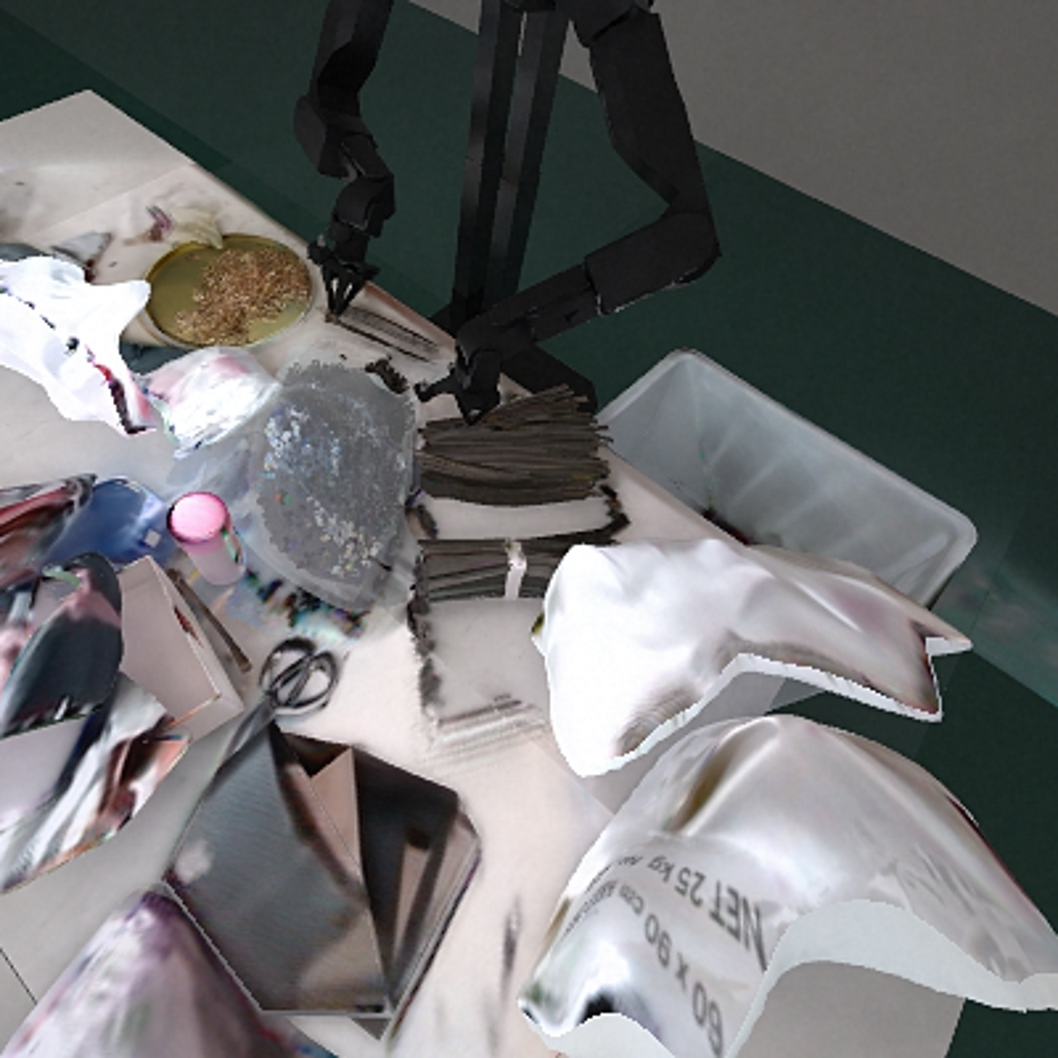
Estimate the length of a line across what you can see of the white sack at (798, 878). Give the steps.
Actual span: about 46.9 cm
Edges: (552, 914), (994, 850)
Apparent span = sqrt((994 - 552)^2 + (914 - 850)^2) = 447 px
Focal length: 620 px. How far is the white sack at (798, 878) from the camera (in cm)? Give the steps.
Distance from the camera = focal length * actual span / apparent span = 620 * 46.9 / 447 = 65.1 cm
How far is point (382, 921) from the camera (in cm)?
74.4
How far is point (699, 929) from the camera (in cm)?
59.1
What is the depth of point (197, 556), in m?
0.868
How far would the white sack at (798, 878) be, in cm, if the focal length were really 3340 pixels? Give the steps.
Distance from the camera = focal length * actual span / apparent span = 3340 * 46.9 / 447 = 350.4 cm
